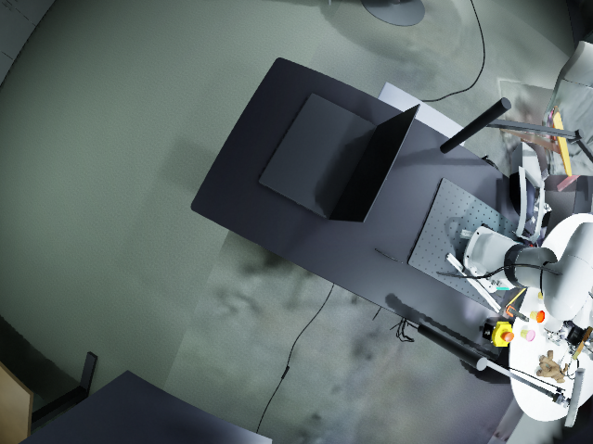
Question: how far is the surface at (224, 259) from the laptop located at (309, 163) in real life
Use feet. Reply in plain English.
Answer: The vector from the laptop located at (309, 163) to the surface at (224, 259) has a length of 3.2 feet.

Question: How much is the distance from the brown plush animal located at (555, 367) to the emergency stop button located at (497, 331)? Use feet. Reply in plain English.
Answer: From the brown plush animal located at (555, 367) to the emergency stop button located at (497, 331) it is 1.6 feet.

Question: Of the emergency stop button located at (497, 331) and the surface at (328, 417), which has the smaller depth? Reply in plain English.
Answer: Depth-wise, of the emergency stop button located at (497, 331) and the surface at (328, 417), the nearer is the emergency stop button located at (497, 331).

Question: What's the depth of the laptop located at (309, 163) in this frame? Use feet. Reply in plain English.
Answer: The depth of the laptop located at (309, 163) is 3.0 feet.

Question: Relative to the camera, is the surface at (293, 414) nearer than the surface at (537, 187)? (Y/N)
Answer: N

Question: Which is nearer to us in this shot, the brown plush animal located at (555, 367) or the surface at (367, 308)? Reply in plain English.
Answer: For the brown plush animal located at (555, 367) versus the surface at (367, 308), closer to the camera is the brown plush animal located at (555, 367).

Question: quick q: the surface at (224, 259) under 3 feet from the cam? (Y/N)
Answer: N

